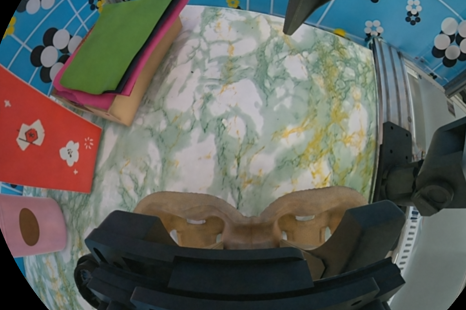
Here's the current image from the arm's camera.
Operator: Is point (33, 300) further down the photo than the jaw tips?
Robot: yes
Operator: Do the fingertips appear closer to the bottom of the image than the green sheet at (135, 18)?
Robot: yes
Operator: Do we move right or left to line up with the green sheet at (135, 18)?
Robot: left
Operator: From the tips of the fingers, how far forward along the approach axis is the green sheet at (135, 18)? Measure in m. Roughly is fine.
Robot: 0.15
